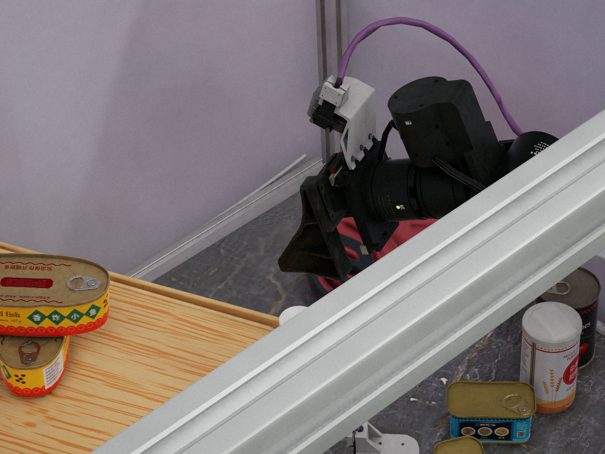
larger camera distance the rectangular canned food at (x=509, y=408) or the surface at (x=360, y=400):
the rectangular canned food at (x=509, y=408)
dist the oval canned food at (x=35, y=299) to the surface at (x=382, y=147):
1.1 feet
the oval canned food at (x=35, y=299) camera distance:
5.5 feet
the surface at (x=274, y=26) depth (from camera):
7.5 feet
